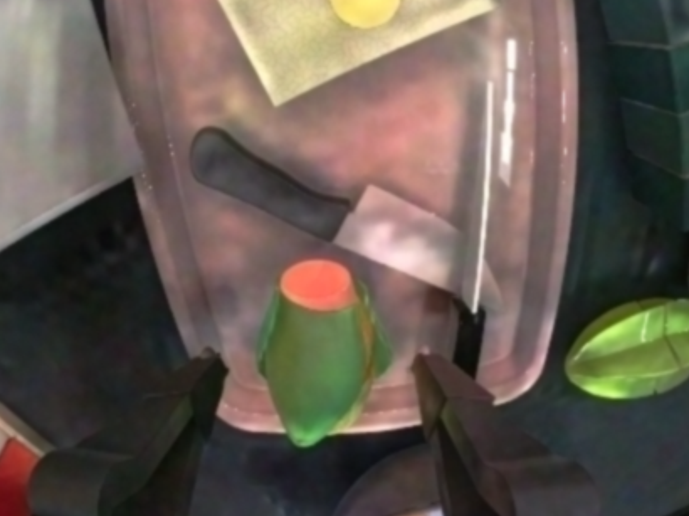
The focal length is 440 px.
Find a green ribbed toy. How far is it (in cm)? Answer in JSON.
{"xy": [676, 316], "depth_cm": 15.1}
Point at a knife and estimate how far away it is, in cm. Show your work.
Position in the image: (404, 247)
Edges: (189, 146), (465, 260)
Span in pixels = sqrt((465 - 189)^2 + (260 - 146)^2) = 299 px
Actual span: about 10.3 cm
Distance from the camera = focal length * actual span / span in pixels = 440 * 10.3 / 299 = 15.2 cm
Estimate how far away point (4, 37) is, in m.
0.08
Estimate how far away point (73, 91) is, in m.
0.10
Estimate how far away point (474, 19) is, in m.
0.13
